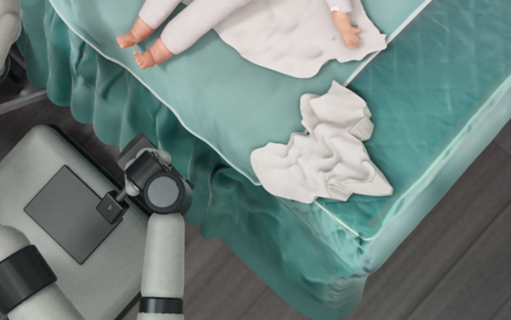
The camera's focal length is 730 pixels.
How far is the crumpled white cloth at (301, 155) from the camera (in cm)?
127.0
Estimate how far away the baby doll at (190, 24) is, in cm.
127.7
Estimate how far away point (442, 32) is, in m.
1.30
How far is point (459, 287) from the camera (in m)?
1.87
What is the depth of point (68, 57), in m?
1.63
